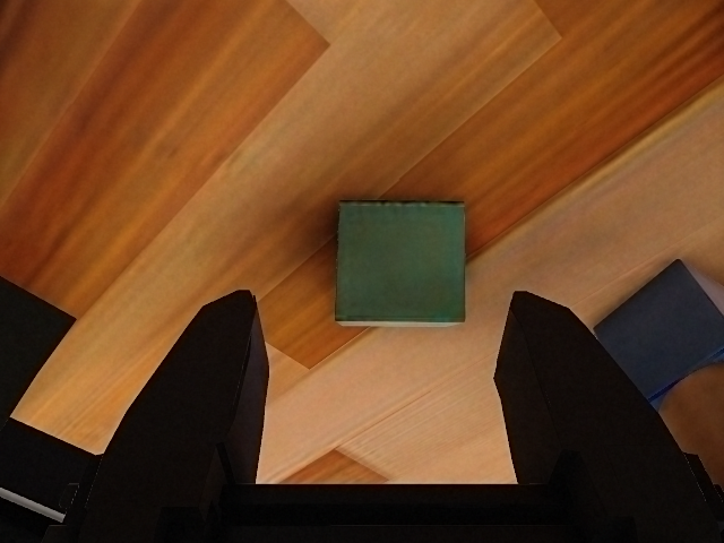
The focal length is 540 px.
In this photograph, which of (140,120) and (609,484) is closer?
(609,484)

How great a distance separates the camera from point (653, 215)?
0.127 m

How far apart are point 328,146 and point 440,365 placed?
7.7cm

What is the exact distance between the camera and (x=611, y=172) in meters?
0.120

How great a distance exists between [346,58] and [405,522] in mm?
83

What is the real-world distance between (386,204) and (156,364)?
8.8 cm

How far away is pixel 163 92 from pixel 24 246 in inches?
2.30

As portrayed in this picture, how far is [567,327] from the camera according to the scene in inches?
3.93

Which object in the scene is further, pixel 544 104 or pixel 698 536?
pixel 544 104

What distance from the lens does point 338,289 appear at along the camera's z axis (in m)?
0.122

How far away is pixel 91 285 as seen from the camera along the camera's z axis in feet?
0.465

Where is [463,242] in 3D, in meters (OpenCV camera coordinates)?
(0.023, -0.007, 0.122)

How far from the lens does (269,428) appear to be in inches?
7.09

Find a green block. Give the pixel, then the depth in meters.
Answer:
(404, 273), 0.122 meters

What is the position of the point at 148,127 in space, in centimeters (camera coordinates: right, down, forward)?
(-4.5, -3.1, 11.4)

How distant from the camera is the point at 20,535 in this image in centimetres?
24.5

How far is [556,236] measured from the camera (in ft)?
0.429

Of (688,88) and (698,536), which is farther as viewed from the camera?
(688,88)
